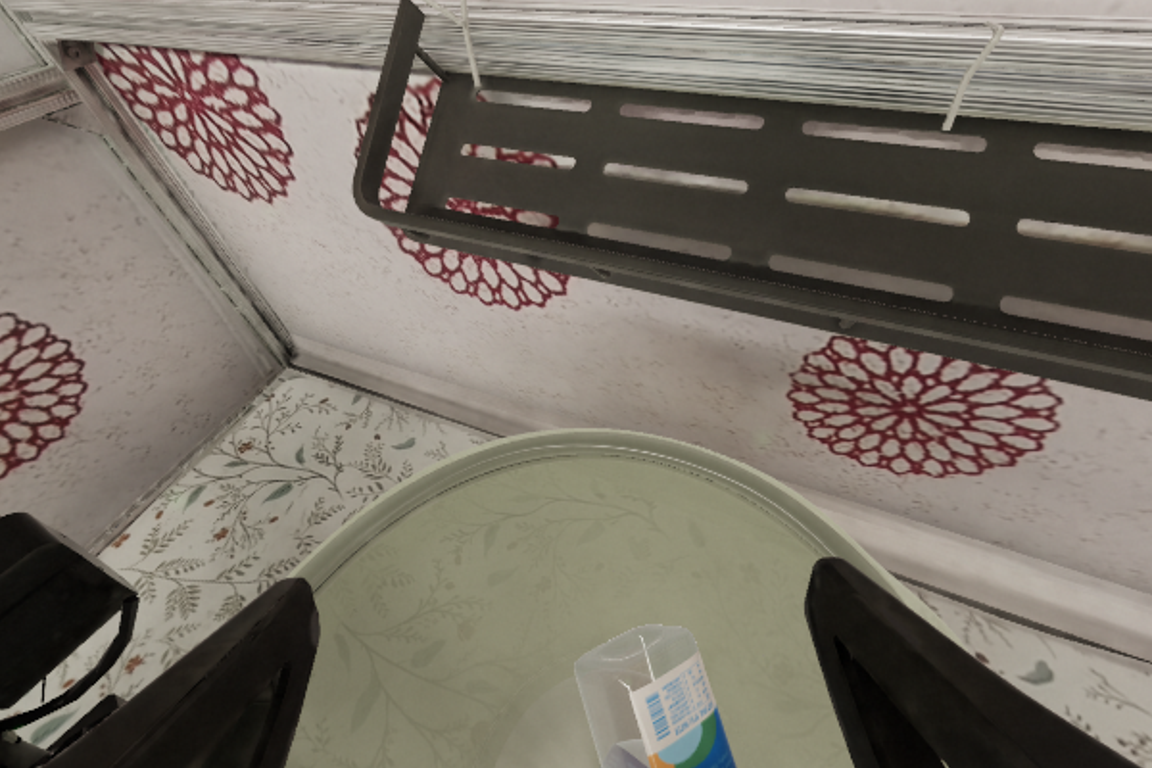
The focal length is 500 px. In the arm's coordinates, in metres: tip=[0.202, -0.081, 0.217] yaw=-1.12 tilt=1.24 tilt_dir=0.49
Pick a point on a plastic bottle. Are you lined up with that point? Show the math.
Plastic bottle: at (669, 694)
Spot straight below the gripper: (623, 747)
Error right in the image ~ 0.026 m
Error up in the image ~ 0.020 m
Image right, in the arm's axes = (cos(yaw), sin(yaw)) = (cos(-1.12), sin(-1.12)) = (0.436, -0.900)
Image up, in the arm's axes = (-sin(yaw), cos(yaw)) = (0.900, 0.436)
Move = error right * image right + error up * image up = 0.026 * (0.436, -0.900) + 0.020 * (0.900, 0.436) = (0.029, -0.015) m
Target = tip + move = (0.202, -0.081) + (0.029, -0.015) = (0.231, -0.096) m
Distance to move = sqrt(0.029**2 + (-0.015)**2) = 0.033 m
Lined up (within 0.02 m)? 0.033 >= 0.02, so no
